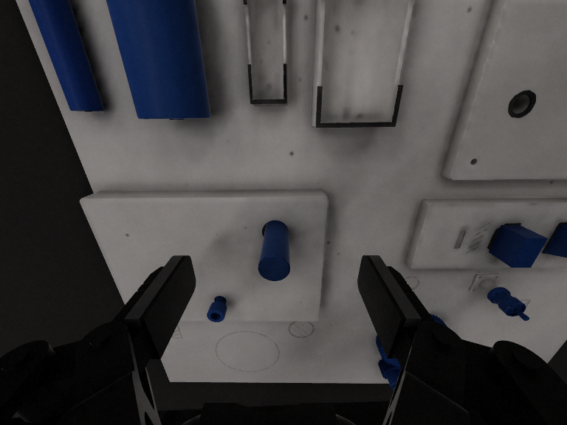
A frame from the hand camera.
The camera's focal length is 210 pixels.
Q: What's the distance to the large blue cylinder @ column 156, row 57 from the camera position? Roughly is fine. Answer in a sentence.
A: The camera sees the large blue cylinder @ column 156, row 57 at a depth of 8 cm.
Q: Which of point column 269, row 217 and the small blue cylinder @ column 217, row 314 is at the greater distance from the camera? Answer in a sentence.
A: Measured from the camera, the farther of point column 269, row 217 and the small blue cylinder @ column 217, row 314 is the small blue cylinder @ column 217, row 314.
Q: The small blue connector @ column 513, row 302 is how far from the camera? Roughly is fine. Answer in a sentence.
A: Along the camera's viewing axis, the small blue connector @ column 513, row 302 is 14 cm out.
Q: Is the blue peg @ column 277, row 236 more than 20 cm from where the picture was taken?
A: No
